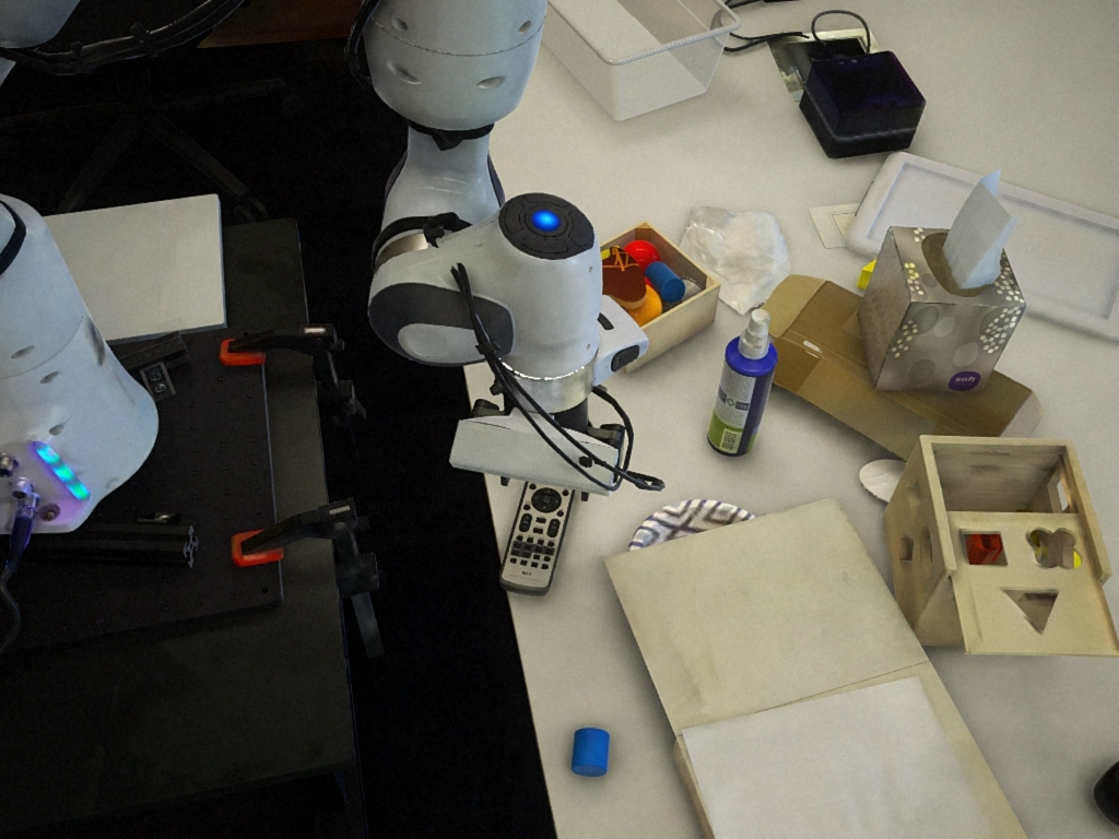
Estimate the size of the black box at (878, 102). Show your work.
Actual size ≈ 15.8 cm
Edge pixels: (802, 113), (923, 96)
Size in the image = sqrt((923 - 802)^2 + (113 - 96)^2) = 122 px
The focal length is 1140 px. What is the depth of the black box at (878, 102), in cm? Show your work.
Distance from the camera = focal length * actual size / size in the image = 1140 * 15.8 / 122 = 147.6 cm
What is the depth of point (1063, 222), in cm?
140.2
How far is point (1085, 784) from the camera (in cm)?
97.7
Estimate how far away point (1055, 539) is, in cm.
103.3
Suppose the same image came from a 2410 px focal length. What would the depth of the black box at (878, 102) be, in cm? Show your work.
Distance from the camera = focal length * actual size / size in the image = 2410 * 15.8 / 122 = 312.1 cm
